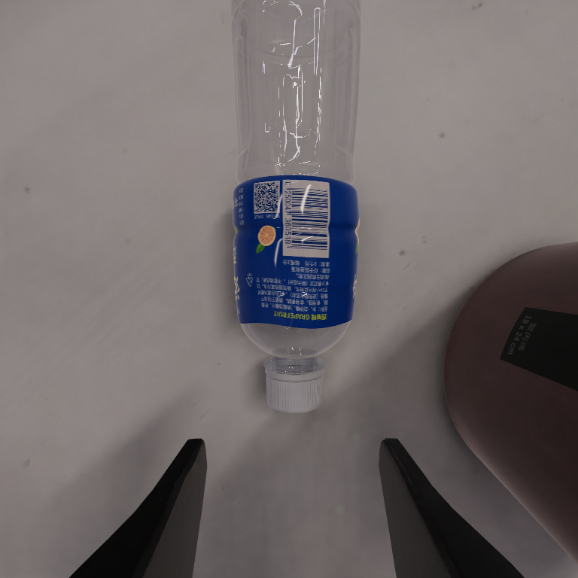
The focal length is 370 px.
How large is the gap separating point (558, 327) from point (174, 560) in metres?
0.159

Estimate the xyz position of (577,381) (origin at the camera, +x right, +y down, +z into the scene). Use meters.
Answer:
(0.102, 0.033, 0.132)

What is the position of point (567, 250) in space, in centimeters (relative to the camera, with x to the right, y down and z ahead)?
(14.5, -2.0, 19.3)

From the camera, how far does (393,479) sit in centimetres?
11.3

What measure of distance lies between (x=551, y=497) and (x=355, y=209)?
0.141 metres

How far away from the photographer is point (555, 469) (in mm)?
137

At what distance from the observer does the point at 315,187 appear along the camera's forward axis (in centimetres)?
16.2

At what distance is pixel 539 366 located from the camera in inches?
5.97

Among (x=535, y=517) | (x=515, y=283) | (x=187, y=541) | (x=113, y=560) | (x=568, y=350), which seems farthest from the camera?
(x=515, y=283)

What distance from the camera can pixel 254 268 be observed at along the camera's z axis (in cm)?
17.0

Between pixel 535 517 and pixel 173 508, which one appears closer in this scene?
pixel 173 508

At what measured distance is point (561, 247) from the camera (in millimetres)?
204

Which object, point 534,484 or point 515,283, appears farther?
point 515,283

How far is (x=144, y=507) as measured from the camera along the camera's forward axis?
95mm

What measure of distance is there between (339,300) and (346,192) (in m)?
0.050

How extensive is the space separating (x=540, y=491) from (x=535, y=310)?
0.247 ft

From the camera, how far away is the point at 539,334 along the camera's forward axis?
0.519ft
